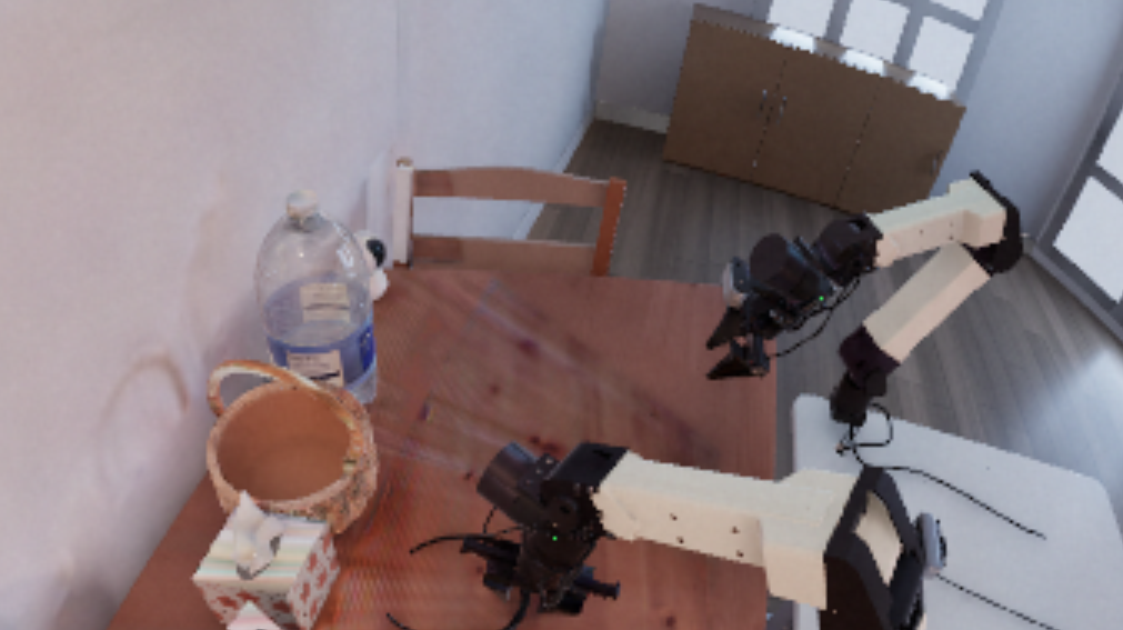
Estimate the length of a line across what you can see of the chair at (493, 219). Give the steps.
Actual size ~ 40.6 cm
Edges: (394, 212), (615, 229)
Apparent size = sqrt((615 - 394)**2 + (229 - 212)**2) = 222 px
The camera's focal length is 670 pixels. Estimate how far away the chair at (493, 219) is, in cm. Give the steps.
Distance from the camera = focal length * actual size / apparent size = 670 * 40.6 / 222 = 122.5 cm
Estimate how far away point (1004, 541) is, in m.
0.877
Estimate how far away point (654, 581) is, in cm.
81.4
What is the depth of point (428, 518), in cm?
84.5
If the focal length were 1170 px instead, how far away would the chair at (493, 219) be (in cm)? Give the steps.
Distance from the camera = focal length * actual size / apparent size = 1170 * 40.6 / 222 = 214.0 cm
